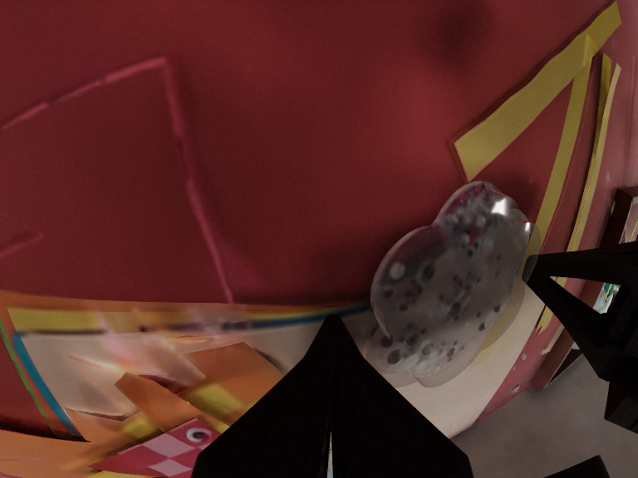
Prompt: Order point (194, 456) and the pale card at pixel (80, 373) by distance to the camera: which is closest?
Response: the pale card at pixel (80, 373)

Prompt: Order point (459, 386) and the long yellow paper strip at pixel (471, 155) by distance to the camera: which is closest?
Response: the long yellow paper strip at pixel (471, 155)

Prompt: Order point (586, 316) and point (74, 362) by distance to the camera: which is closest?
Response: point (74, 362)

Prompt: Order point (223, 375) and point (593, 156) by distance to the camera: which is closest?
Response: point (223, 375)

